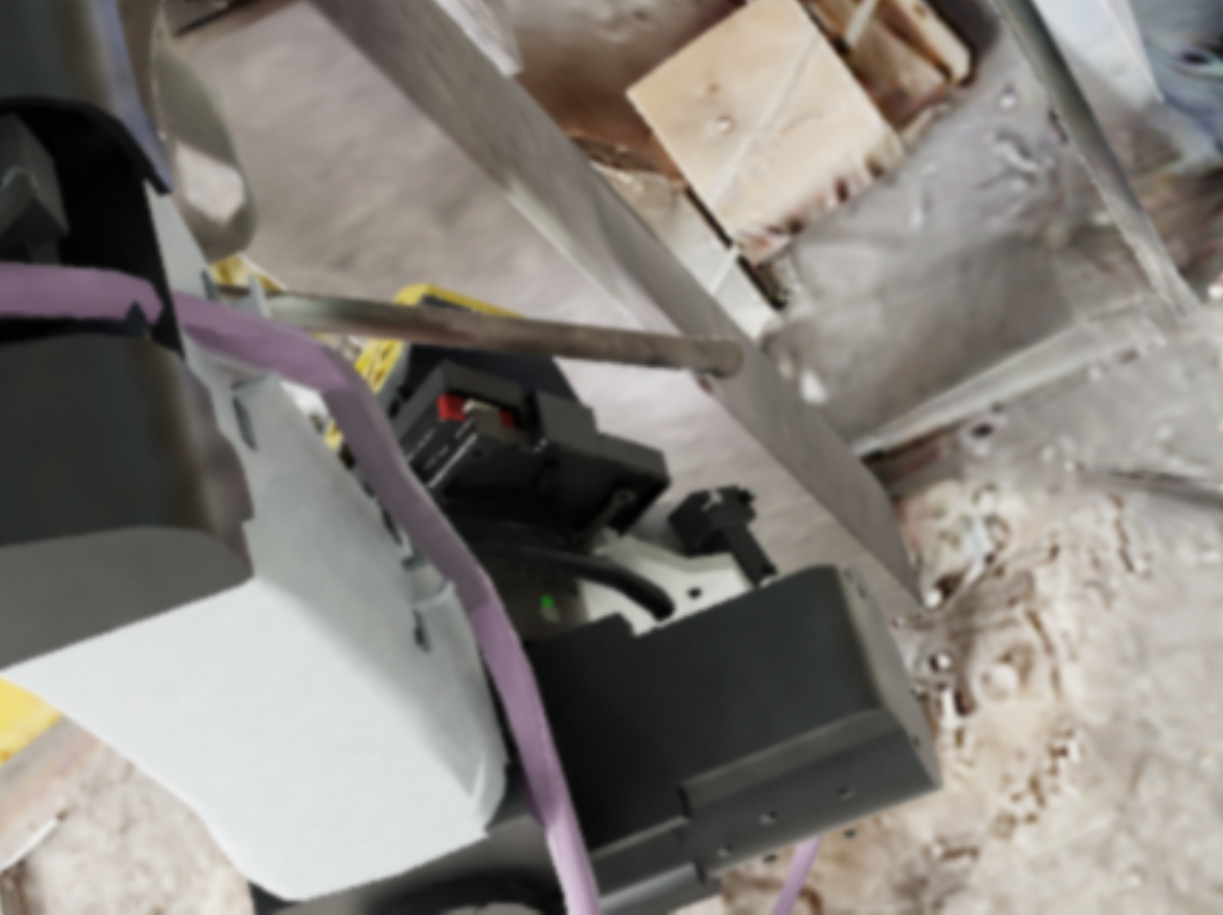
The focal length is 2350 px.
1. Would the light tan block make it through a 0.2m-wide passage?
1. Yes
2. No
1
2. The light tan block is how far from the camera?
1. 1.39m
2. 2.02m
1
